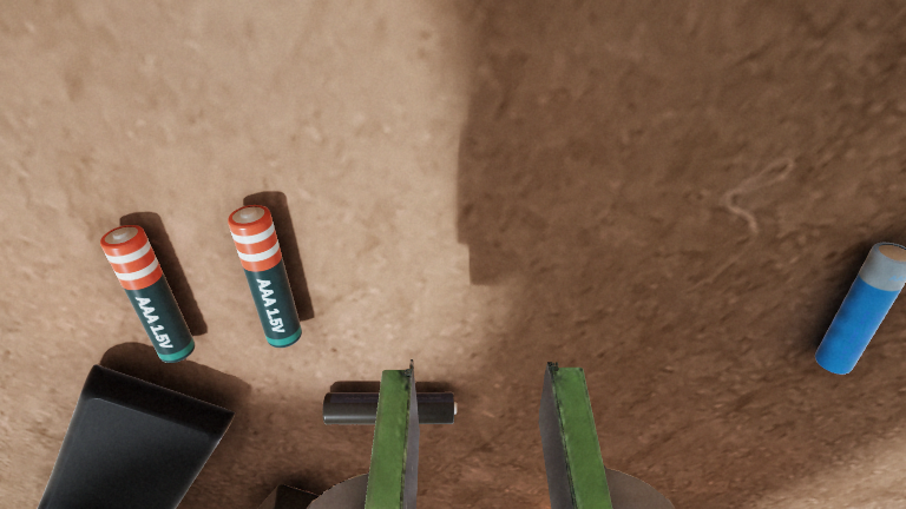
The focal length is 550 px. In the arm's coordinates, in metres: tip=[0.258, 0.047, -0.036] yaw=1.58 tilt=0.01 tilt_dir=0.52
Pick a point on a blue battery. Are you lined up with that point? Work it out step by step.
Blue battery: pixel (887, 281)
Where the gripper would land: (473, 291)
Offset right in the image ≈ 0.110 m
Offset up in the image ≈ 0.012 m
Image right, in the arm's axes = (cos(yaw), sin(yaw)) = (cos(1.58), sin(1.58)) = (-0.009, 1.000)
Image up, in the arm's axes = (-sin(yaw), cos(yaw)) = (-1.000, -0.009)
Move = offset right × image right + offset up × image up = 0.110 × (-0.009, 1.000) + 0.012 × (-1.000, -0.009) = (-0.013, 0.110) m
Goal = tip + move = (0.258, 0.047) + (-0.013, 0.110) = (0.245, 0.157) m
Length of the move = √((-0.013)² + 0.110²) = 0.111 m
Lined up (within 0.02 m)? 0.111 ≥ 0.02, so no
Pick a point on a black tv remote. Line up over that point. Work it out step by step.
Black tv remote: pixel (149, 442)
Where the gripper would land: (473, 291)
Offset right in the image ≈ -0.103 m
Offset up in the image ≈ -0.049 m
Image right, in the arm's axes = (cos(yaw), sin(yaw)) = (cos(1.58), sin(1.58)) = (-0.009, 1.000)
Image up, in the arm's axes = (-sin(yaw), cos(yaw)) = (-1.000, -0.009)
Move = offset right × image right + offset up × image up = -0.103 × (-0.009, 1.000) + (-0.049) × (-1.000, -0.009) = (0.050, -0.103) m
Goal = tip + move = (0.258, 0.047) + (0.050, -0.103) = (0.308, -0.056) m
Length of the move = √(0.050² + (-0.103)²) = 0.114 m
Lined up already (within 0.02 m)? 0.114 ≥ 0.02, so no
